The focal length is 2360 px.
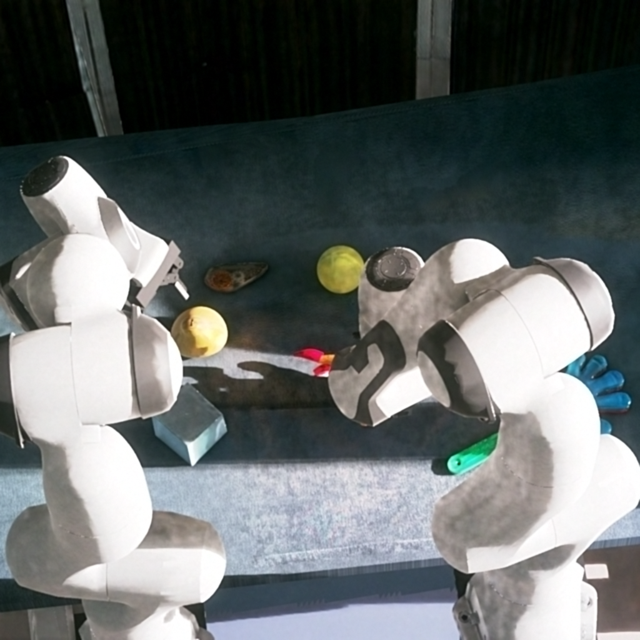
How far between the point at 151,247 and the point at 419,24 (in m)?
0.702

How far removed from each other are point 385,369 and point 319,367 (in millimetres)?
453

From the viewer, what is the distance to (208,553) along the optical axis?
271.2cm

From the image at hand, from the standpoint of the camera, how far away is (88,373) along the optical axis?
96.79 inches

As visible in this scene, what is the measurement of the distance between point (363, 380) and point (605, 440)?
293 mm

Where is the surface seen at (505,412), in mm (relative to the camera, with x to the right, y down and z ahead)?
(198, 99, 2502)

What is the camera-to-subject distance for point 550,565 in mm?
2831

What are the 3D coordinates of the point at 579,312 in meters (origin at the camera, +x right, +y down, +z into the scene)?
(0.273, -0.008, 2.479)

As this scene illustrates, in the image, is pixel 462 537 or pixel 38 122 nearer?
pixel 462 537

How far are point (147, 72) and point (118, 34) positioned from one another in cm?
11.2

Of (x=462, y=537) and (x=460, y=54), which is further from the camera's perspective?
(x=460, y=54)

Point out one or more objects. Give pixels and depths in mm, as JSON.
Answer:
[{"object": "yellow green ball", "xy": [347, 270], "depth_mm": 3243}, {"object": "yellow pear", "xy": [210, 330], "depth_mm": 3199}, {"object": "white cube", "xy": [192, 412], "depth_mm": 3142}, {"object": "orange rubber chicken", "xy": [322, 360], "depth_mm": 3210}]

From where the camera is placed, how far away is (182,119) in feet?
11.897

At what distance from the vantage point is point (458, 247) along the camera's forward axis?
2559 mm

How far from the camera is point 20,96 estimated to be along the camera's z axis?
3465 mm

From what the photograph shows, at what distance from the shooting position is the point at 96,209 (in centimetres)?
286.4

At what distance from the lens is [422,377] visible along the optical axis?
249.4cm

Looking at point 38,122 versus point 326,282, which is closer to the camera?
point 326,282
